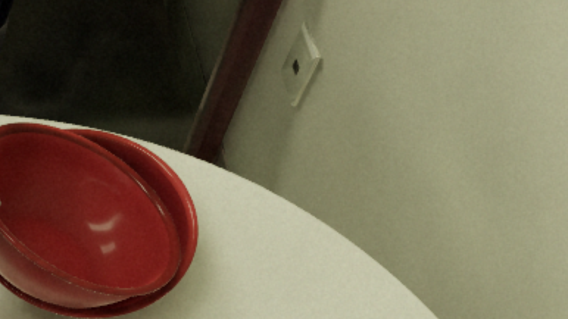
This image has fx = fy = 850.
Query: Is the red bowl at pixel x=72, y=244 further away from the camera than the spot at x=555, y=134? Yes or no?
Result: no
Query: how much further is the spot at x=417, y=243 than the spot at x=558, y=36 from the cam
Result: 0.232 meters
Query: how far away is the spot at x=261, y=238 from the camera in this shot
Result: 0.748 meters
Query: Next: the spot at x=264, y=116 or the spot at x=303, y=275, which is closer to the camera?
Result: the spot at x=303, y=275
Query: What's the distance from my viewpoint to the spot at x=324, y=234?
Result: 0.773 meters
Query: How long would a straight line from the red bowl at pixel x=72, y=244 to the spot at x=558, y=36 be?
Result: 0.476 meters
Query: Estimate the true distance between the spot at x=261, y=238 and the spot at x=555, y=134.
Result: 0.298 meters
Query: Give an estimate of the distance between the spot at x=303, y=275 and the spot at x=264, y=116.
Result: 0.737 meters
